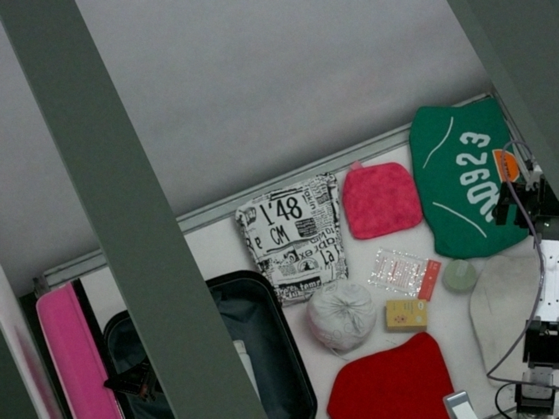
Depth-wise, how much farther is the pink folded cloth near (375, 210) than the spot at pixel (558, 308)?
A. 0.38 m
B. 0.63 m
B
What's the distance from my viewpoint to the small yellow box near (406, 312)?
A. 4.42 m
B. 7.09 m
C. 18.29 m
D. 11.39 m
A
I want to know how far the white drawstring pouch near (351, 304) is from the camera.
A. 4.35 m
B. 0.93 m
C. 2.01 m
A
